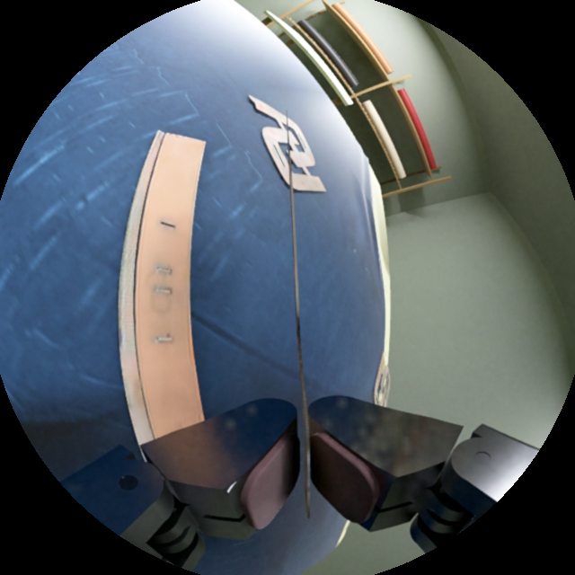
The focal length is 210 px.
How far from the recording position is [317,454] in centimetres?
5.0

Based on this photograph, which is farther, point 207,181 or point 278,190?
point 278,190

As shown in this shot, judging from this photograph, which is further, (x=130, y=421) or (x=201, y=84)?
(x=201, y=84)

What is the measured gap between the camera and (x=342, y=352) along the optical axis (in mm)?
225

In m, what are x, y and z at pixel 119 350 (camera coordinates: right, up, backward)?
(-0.072, -0.027, -0.065)

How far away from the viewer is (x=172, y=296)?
0.297 feet

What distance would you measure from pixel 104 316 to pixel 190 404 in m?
0.059

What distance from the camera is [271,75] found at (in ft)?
0.739

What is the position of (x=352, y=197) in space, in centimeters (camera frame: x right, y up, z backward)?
(12.9, 17.9, -37.0)

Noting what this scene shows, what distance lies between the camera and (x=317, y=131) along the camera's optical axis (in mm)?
309

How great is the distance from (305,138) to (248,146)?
0.156 m

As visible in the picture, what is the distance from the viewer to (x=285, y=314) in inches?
6.20

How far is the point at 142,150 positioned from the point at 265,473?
15.5cm

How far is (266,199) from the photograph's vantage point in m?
0.162

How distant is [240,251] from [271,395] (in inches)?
4.03

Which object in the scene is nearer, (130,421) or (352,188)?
(130,421)

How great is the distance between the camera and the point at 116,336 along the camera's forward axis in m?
0.067
